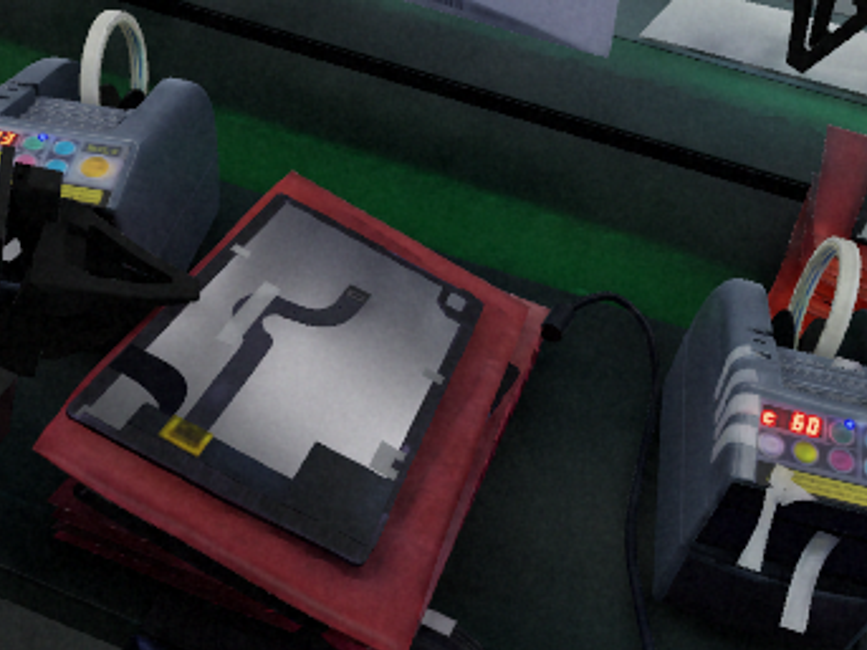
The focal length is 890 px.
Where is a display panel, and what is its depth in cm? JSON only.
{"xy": [314, 441], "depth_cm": 44.9}
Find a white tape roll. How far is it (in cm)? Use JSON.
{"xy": [850, 276], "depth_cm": 48.8}
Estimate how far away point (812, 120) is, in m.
1.109
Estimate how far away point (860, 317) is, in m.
0.551
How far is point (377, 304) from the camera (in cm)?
54.3
